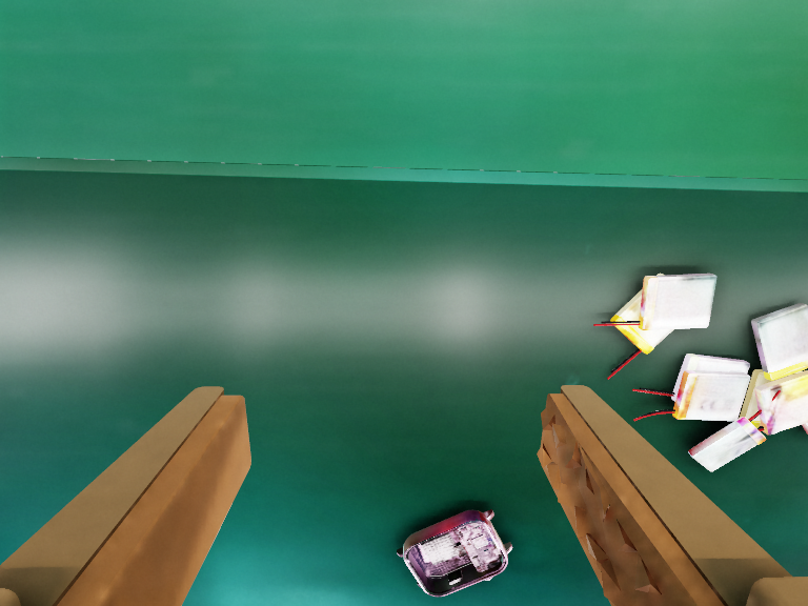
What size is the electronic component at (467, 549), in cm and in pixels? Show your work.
Physical size ≈ 4.5 cm
Edges: (412, 573), (498, 536)
Apparent size = sqrt((498 - 412)^2 + (573 - 536)^2) = 94 px
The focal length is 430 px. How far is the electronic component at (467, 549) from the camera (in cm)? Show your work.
Distance = focal length * physical size / apparent size = 430 * 4.5 / 94 = 20.6 cm
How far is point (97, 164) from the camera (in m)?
0.159
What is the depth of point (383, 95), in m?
0.155
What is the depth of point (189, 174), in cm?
16.0
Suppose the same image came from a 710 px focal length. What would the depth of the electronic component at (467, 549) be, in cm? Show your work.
Distance = focal length * physical size / apparent size = 710 * 4.5 / 94 = 34.0 cm
